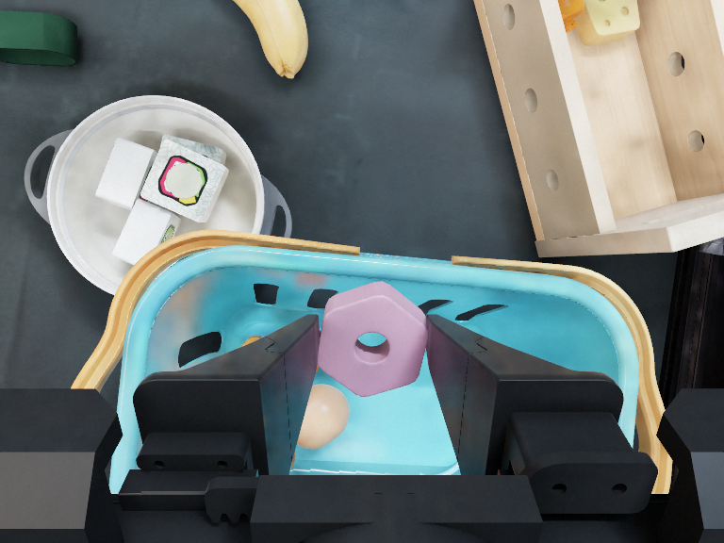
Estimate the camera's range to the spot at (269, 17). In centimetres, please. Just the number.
34.4
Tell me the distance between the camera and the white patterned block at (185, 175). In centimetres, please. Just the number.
31.8
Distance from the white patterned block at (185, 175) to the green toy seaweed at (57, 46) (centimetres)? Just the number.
11.2
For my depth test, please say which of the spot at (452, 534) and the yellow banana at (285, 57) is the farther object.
yellow banana at (285, 57)
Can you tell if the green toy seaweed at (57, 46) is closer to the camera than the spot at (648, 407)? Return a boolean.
False
